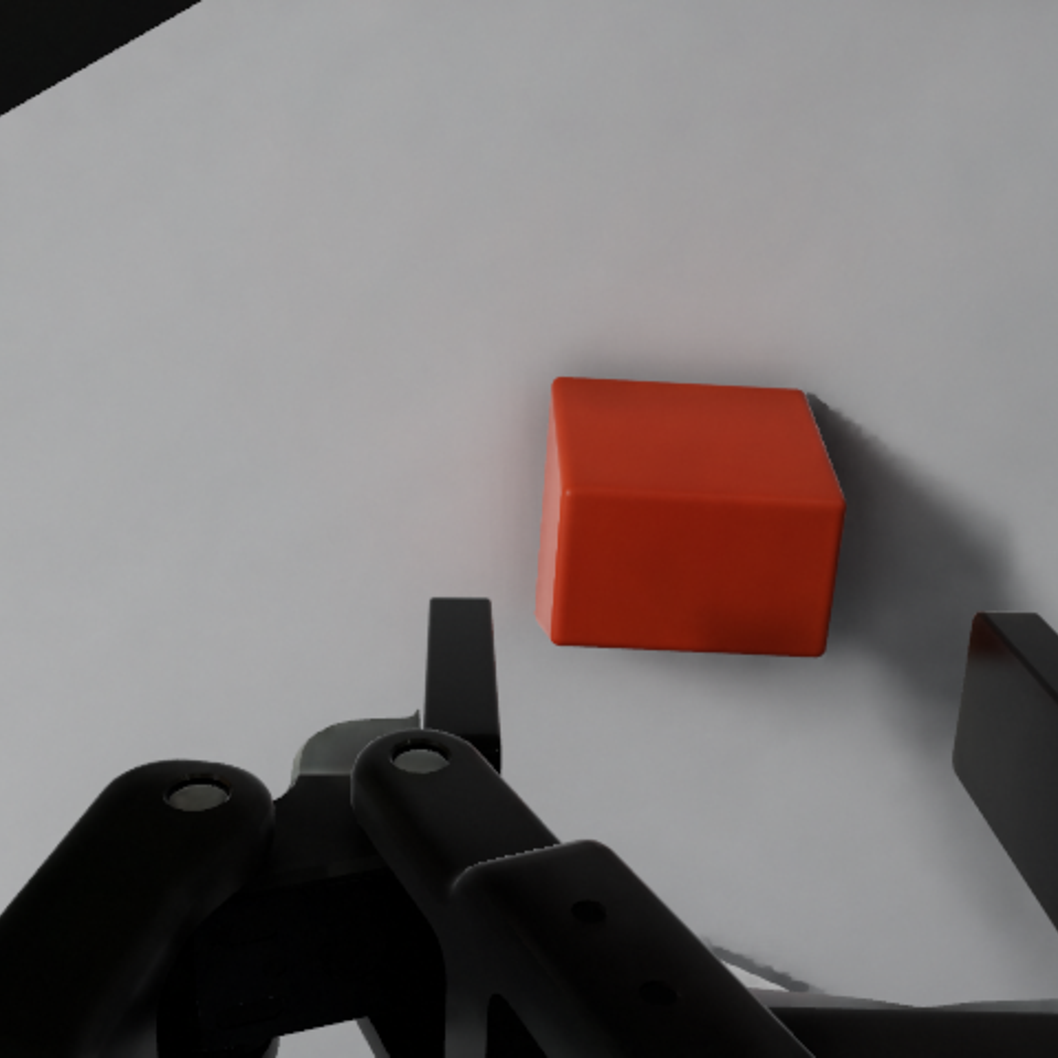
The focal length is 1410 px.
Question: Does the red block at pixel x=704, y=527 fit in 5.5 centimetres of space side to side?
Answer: yes

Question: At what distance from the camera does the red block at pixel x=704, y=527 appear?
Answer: 0.196 metres

